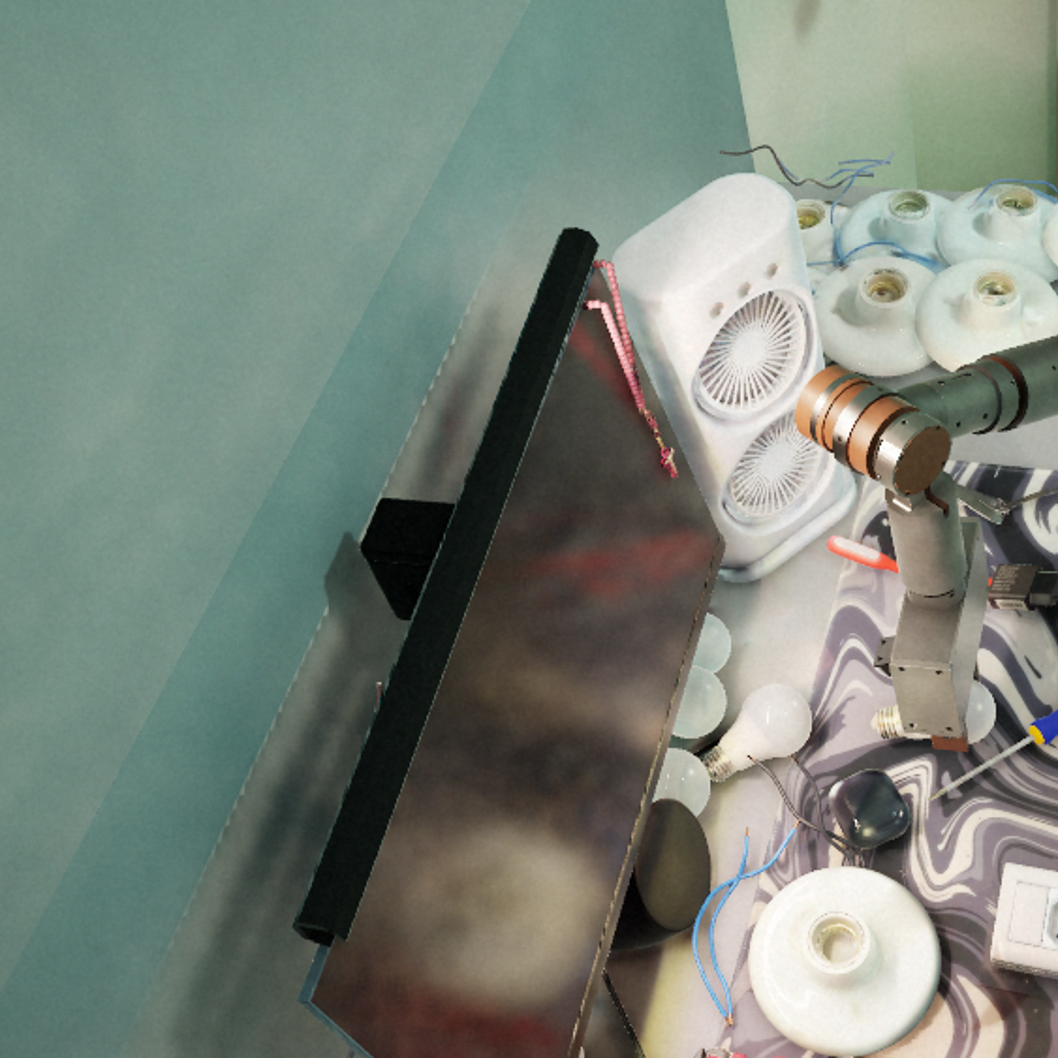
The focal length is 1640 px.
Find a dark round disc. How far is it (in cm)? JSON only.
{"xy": [677, 865], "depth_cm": 125.0}
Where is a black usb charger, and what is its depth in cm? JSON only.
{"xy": [1017, 596], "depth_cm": 135.7}
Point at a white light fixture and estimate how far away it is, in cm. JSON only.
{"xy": [878, 335], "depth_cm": 157.8}
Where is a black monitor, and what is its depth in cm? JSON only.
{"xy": [551, 611], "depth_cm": 108.3}
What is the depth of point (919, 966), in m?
1.190
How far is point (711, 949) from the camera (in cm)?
124.5
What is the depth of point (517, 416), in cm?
99.5
